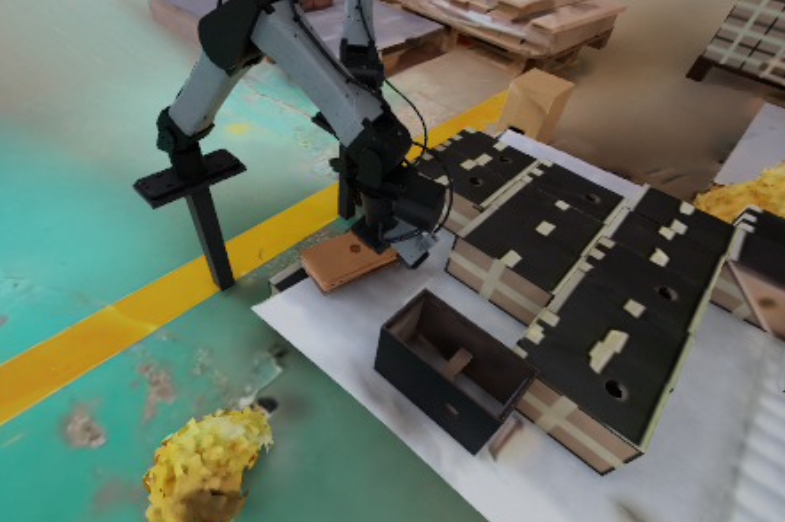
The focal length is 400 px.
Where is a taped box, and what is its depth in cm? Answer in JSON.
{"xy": [483, 258], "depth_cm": 77.6}
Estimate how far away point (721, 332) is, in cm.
83.8
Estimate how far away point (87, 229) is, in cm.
119.3
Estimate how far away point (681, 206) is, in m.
0.92
